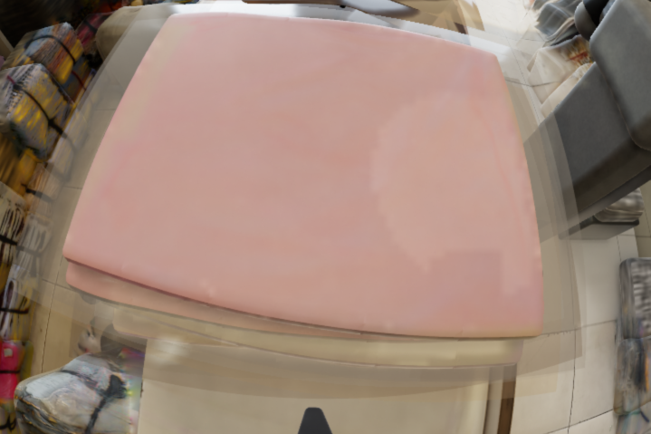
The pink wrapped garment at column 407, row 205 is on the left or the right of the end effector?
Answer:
right
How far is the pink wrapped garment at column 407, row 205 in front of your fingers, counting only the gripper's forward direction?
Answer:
about 10.4 cm
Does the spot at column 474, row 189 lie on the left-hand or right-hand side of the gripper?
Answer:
right
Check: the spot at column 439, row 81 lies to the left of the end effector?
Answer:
no
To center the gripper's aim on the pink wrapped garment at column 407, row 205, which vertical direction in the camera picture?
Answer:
up
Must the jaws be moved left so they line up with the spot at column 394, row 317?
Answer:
no
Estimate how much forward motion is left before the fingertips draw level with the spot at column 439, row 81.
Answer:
about 16.8 cm
